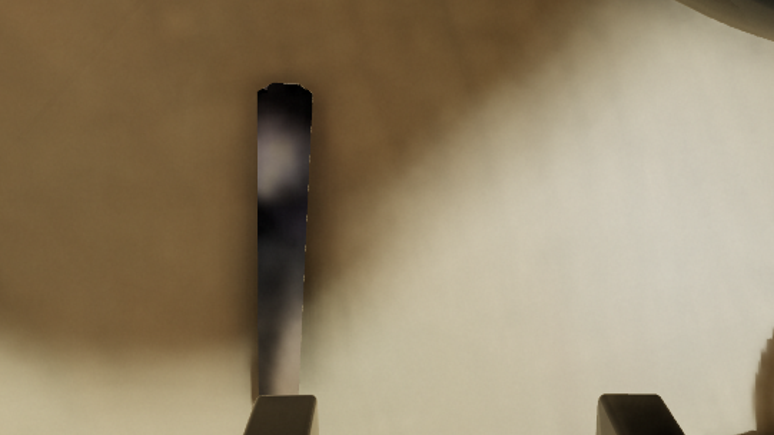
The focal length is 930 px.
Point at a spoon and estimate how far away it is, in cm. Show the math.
Position in the image: (273, 221)
Edges: (257, 239), (306, 239)
Size in pixels = 306 - 257 = 49 px
Actual size ~ 1.2 cm
Depth = focal length * actual size / size in pixels = 930 * 1.2 / 49 = 22.8 cm
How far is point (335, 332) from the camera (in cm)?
23.8
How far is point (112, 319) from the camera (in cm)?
23.7
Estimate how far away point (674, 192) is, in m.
0.23
